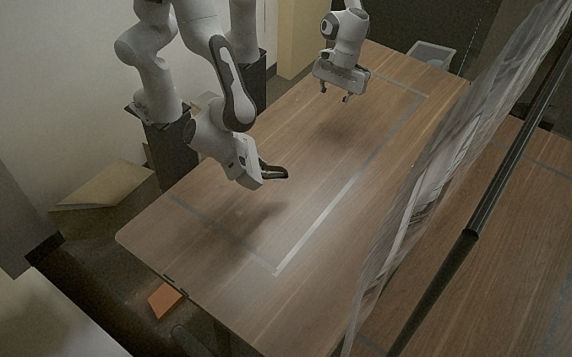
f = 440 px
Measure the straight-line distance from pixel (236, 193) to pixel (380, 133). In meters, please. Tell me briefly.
Estimated: 0.62 m.
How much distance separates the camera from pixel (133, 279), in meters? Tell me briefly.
I'd estimate 2.21 m.
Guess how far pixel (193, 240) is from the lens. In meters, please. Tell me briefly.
The camera is 1.37 m from pixel (193, 240).
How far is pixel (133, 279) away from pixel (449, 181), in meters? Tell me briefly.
Estimated: 1.67 m.
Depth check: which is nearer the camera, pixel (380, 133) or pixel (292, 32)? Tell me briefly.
Pixel (380, 133) is the nearer one.
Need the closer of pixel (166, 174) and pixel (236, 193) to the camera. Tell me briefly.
Pixel (236, 193), by the look of it.
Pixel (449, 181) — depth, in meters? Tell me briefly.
Pixel (449, 181) sits about 1.18 m away.
